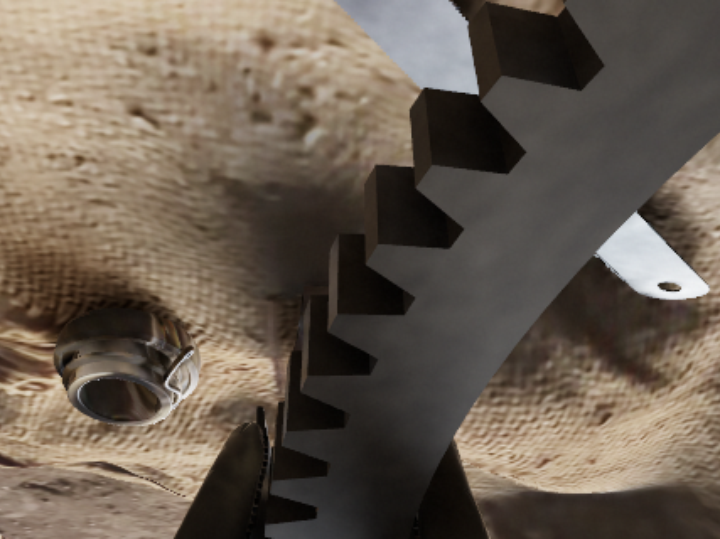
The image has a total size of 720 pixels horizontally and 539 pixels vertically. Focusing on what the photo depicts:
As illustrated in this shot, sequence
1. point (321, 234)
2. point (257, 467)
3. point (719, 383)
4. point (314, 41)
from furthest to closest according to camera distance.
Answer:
point (719, 383) → point (321, 234) → point (314, 41) → point (257, 467)

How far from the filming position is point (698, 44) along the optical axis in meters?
0.053

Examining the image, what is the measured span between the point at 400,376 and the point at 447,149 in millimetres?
21

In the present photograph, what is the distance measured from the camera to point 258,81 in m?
0.260

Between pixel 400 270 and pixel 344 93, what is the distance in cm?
20.5

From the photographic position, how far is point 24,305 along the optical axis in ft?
1.135

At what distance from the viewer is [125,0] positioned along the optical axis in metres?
0.232

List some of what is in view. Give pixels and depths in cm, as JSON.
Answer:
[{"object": "metal bearing sleeve", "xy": [159, 362], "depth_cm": 34.4}, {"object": "dark toothed flywheel ring", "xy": [452, 256], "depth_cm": 6.5}]

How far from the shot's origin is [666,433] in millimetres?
379

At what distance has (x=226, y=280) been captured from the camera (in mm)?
323

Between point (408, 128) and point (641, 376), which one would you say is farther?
point (641, 376)

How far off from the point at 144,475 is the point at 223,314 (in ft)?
0.541

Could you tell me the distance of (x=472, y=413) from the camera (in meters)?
0.332

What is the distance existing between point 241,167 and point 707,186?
0.139 meters

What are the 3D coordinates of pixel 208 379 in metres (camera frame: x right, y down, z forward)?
(-0.065, 0.047, 0.395)

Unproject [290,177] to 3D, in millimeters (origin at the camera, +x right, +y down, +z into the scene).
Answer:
(-21, -28, 279)

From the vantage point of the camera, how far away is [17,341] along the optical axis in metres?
0.360

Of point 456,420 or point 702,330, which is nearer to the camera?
point 456,420
